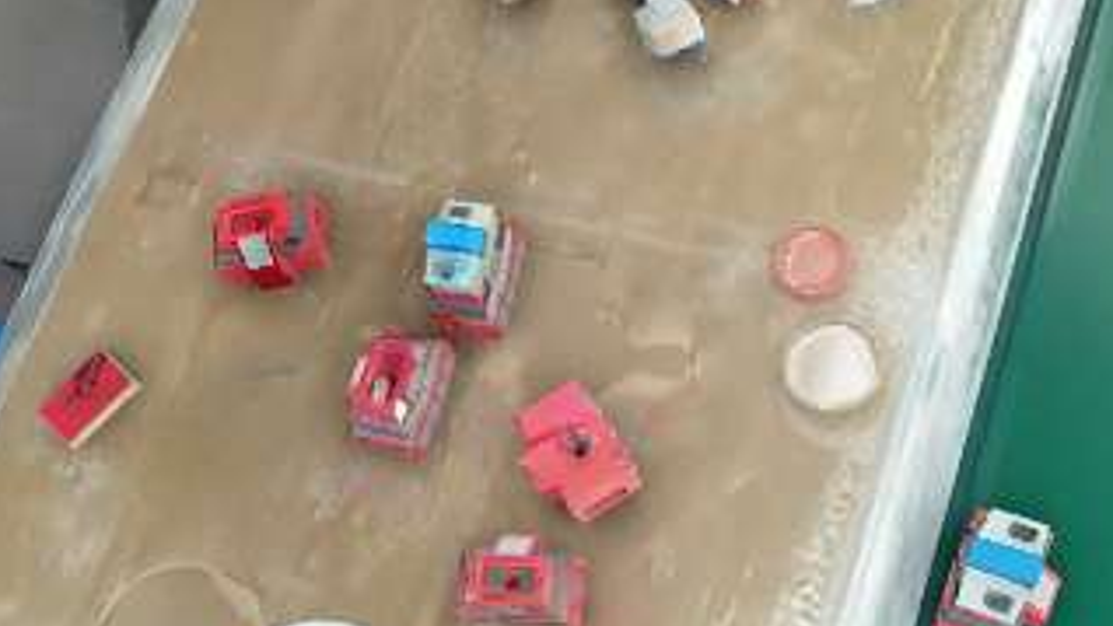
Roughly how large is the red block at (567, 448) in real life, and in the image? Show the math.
Physical span ≈ 5.0 cm
Endpoints: (537, 402), (606, 506)
Span in the image = √((606 − 537)² + (506 − 402)²) = 125 px
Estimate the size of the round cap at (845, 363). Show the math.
Physical span ≈ 4.0 cm
Endpoints: (784, 363), (885, 363)
Span in the image = 885 − 784 = 101 px
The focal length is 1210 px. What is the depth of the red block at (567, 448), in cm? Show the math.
Distance from the camera = focal length × physical span ÷ span in the image = 1210 × 5.0 ÷ 125 = 48.4 cm
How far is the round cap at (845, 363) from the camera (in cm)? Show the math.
Distance from the camera = focal length × physical span ÷ span in the image = 1210 × 4.0 ÷ 101 = 47.9 cm
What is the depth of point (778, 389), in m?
0.492
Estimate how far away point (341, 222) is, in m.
0.554
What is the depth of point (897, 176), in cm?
50.8
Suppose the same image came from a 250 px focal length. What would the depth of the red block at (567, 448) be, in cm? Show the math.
Distance from the camera = focal length × physical span ÷ span in the image = 250 × 5.0 ÷ 125 = 10.0 cm
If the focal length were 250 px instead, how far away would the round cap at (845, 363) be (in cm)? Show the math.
Distance from the camera = focal length × physical span ÷ span in the image = 250 × 4.0 ÷ 101 = 9.9 cm
